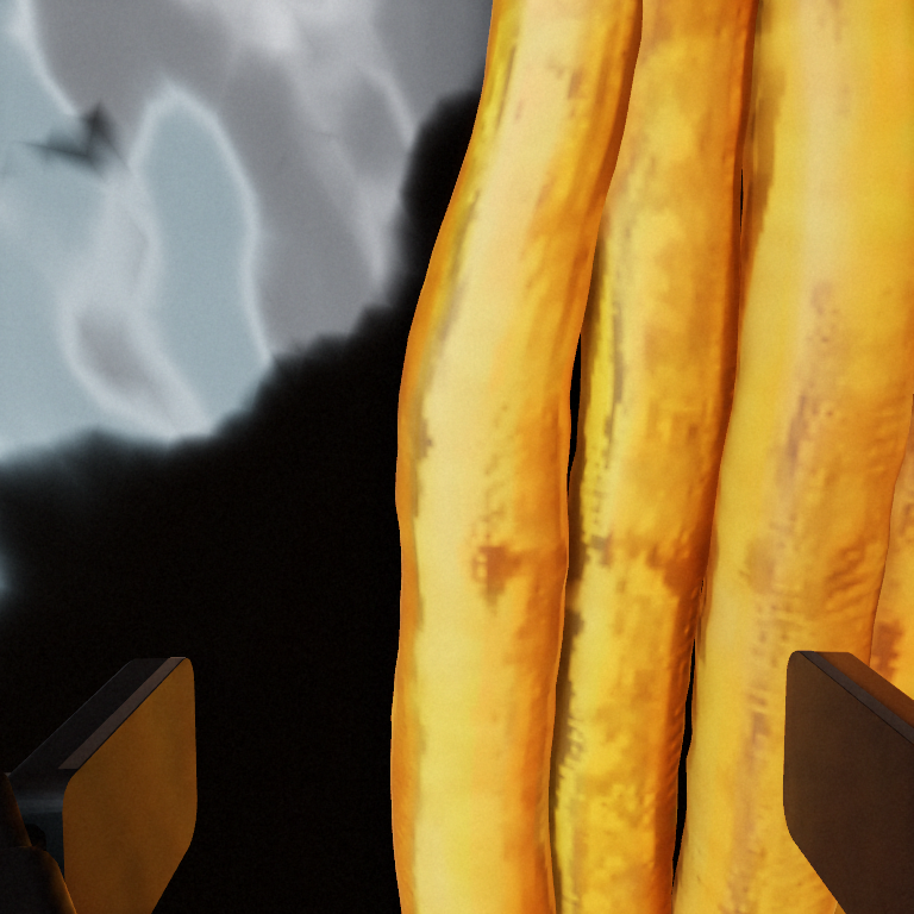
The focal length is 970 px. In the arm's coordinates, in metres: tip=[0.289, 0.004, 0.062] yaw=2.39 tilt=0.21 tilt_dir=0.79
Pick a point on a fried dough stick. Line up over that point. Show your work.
Fried dough stick: pixel (540, 692)
Where the gripper would land: (479, 517)
Error right in the picture ≈ 0.013 m
Error up in the picture ≈ -0.040 m
Picture right, in the arm's axes = (cos(yaw), sin(yaw)) = (cos(2.39), sin(2.39)) = (-0.731, 0.683)
Picture up, in the arm's axes = (-sin(yaw), cos(yaw)) = (-0.683, -0.731)
Move = error right × picture right + error up × picture up = 0.013 × (-0.731, 0.683) + (-0.040) × (-0.683, -0.731) = (0.018, 0.038) m
Goal = tip + move = (0.289, 0.004) + (0.018, 0.038) = (0.307, 0.042) m
Distance to move = √(0.018² + 0.038²) = 0.042 m
Lined up before the move (within 0.02 m)? 0.042 ≥ 0.02, so no
